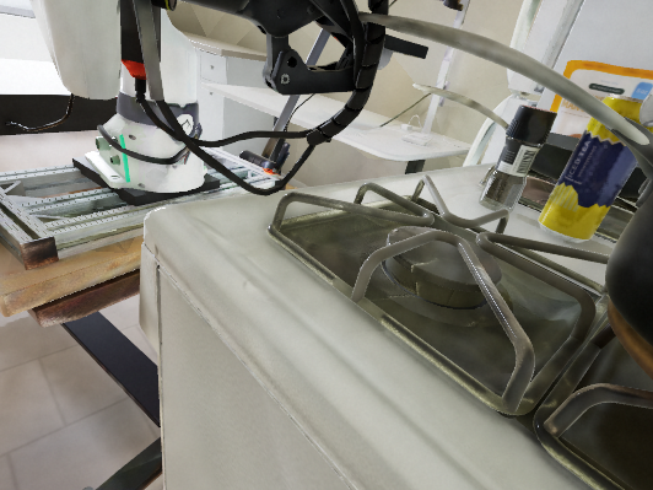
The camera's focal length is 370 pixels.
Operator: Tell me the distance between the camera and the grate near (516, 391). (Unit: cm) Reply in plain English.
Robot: The camera is 17.7 cm from the grate near (516, 391).
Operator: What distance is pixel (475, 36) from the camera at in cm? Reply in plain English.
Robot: Approximately 17.1 cm.
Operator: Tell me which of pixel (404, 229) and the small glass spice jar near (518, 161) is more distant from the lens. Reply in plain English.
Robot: The small glass spice jar near (518, 161), it's more distant.
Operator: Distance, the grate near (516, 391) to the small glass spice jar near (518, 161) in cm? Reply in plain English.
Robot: Best guess: 33.2 cm.
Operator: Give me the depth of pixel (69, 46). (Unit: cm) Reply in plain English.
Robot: Its depth is about 12.5 cm.
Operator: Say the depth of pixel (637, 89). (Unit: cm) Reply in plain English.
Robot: I'd estimate 59.1 cm.
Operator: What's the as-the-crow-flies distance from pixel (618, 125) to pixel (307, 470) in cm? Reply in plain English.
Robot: Straight line: 21.3 cm.
